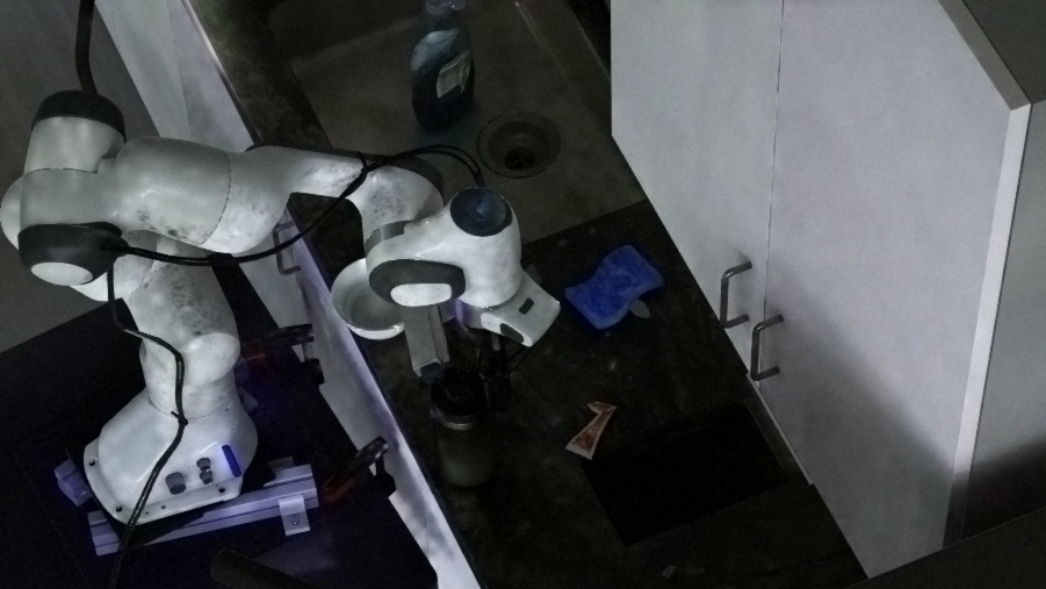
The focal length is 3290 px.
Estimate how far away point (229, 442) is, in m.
4.145
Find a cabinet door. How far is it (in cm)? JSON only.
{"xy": [897, 237], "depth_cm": 303.7}
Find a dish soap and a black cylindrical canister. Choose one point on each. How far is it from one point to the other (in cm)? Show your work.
Dish soap: at (444, 50), depth ≈ 448.4 cm
Black cylindrical canister: at (463, 446), depth ≈ 405.5 cm
Offset across the image ≈ 56.1 cm
Depth offset = 448.4 - 405.5 = 42.9 cm
Total distance = √(offset across the image² + depth offset²) = √(56.1² + 42.9²) = 70.6 cm
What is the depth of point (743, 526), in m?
4.109
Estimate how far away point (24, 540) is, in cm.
424.6
